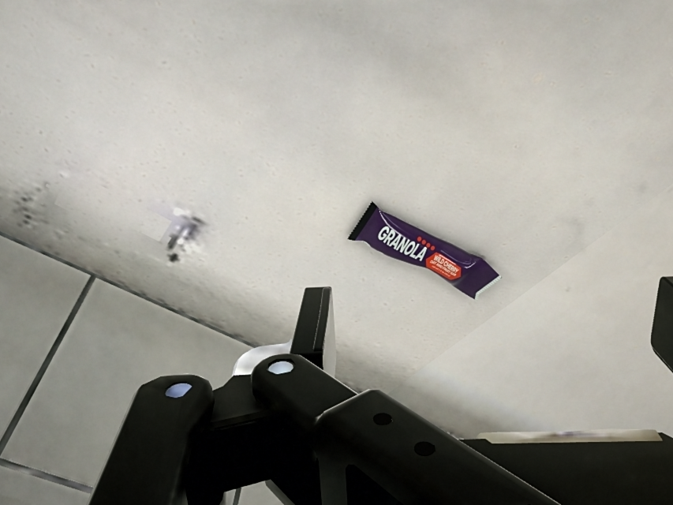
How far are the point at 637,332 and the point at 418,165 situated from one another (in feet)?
1.02

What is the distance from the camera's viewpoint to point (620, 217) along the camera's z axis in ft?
1.68

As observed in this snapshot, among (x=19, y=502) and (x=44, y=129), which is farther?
(x=44, y=129)

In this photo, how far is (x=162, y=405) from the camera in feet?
0.35

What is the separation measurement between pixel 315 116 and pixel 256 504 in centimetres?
36.3

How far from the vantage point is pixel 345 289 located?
605 millimetres

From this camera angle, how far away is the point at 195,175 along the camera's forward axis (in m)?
0.53

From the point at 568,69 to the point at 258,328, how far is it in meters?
0.41

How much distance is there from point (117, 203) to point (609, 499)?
21.03 inches

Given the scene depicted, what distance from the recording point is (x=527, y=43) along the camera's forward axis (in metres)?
0.42

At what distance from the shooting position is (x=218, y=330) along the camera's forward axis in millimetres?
666

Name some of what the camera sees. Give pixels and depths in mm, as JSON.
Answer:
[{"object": "purple snack bar", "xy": [458, 274], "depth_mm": 546}]

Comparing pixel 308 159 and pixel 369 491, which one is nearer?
pixel 369 491

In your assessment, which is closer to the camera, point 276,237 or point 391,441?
point 391,441

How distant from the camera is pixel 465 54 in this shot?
1.397 feet

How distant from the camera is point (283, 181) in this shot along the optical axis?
52.0cm

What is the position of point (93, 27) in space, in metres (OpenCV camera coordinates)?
(-0.175, -0.162, 0.441)

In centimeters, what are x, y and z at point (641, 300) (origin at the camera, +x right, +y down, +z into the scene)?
(29.9, 4.7, 57.7)
